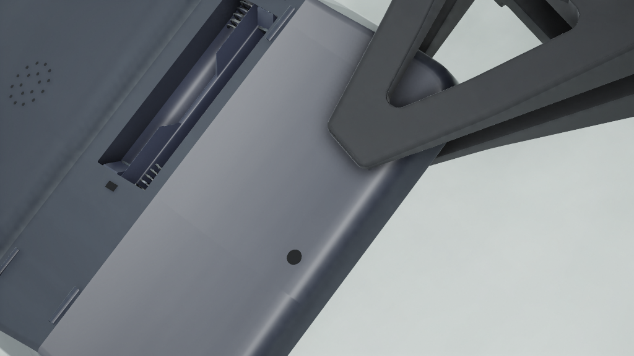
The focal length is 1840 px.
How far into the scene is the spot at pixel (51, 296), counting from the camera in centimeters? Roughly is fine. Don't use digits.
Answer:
Forty-four centimetres
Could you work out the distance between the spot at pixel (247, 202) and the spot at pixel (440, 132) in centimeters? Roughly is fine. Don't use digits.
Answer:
Five centimetres
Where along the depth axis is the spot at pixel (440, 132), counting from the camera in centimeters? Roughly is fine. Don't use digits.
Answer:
Forty-three centimetres
